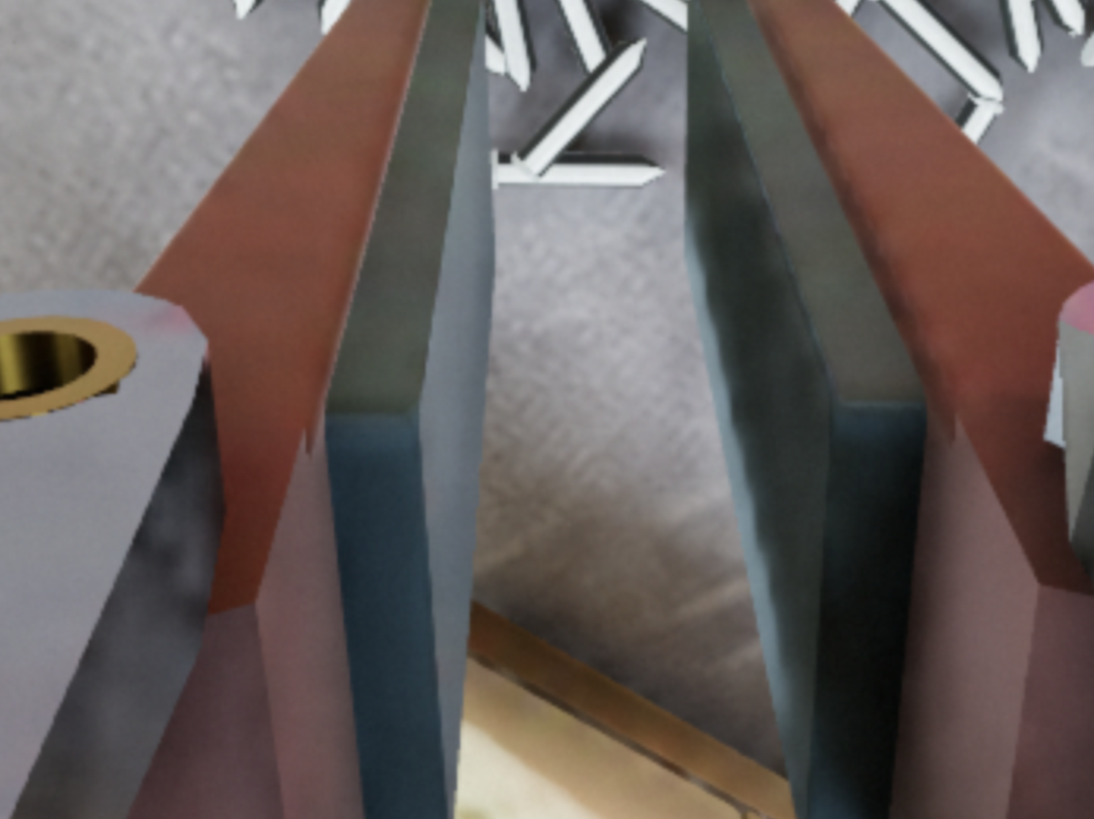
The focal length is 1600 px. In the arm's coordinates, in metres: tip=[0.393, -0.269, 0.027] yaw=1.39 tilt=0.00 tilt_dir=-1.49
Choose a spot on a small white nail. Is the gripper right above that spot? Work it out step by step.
Small white nail: at (572, 14)
Where the gripper would land: (582, 47)
Gap right in the image ~ -0.001 m
Gap up in the image ~ 0.003 m
Image right, in the arm's axes = (cos(yaw), sin(yaw)) = (cos(1.39), sin(1.39)) = (0.180, 0.984)
Image up, in the arm's axes = (-sin(yaw), cos(yaw)) = (-0.984, 0.180)
Move = gap right * image right + gap up * image up = -0.001 * (0.180, 0.984) + 0.003 * (-0.984, 0.180) = (-0.003, 0.000) m
Target = tip + move = (0.393, -0.269) + (-0.003, 0.000) = (0.390, -0.269) m
Length of the move = sqrt((-0.003)**2 + 0.000**2) = 0.003 m
Lined up (within 0.02 m)? 0.003 < 0.02, so yes
